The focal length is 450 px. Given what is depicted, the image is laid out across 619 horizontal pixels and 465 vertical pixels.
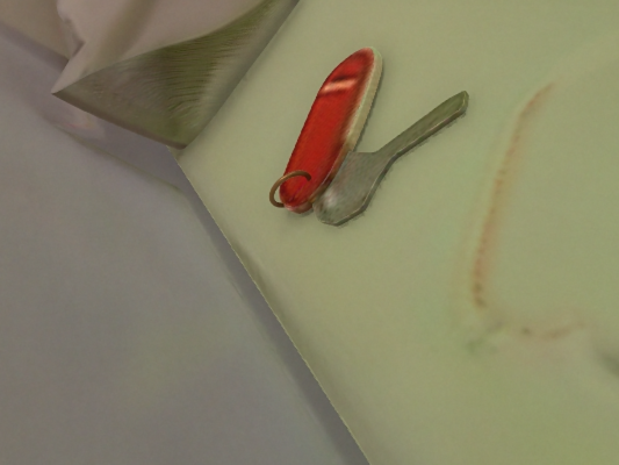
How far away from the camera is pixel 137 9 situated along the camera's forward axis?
220mm

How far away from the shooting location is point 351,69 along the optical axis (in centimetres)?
14.6

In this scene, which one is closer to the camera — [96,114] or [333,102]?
[333,102]

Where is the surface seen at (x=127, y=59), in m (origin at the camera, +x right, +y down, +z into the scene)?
(-0.078, -0.074, 0.189)

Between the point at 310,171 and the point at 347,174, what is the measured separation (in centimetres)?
1.4

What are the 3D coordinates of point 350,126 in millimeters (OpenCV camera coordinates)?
(12, -31, 133)

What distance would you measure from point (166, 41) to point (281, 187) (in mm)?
103

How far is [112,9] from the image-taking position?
230mm

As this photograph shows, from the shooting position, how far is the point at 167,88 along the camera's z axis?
0.668 feet

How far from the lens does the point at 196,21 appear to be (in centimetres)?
20.5

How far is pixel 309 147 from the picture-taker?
5.64 inches

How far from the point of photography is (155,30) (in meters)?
0.204

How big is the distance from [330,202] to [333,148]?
0.018 meters

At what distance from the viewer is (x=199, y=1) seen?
21.2cm

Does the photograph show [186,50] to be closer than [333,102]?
No

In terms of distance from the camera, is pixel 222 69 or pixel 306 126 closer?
pixel 306 126

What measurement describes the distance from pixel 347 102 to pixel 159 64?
0.102 meters

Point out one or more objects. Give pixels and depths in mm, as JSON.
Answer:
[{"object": "red key tag", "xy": [333, 128], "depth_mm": 138}]
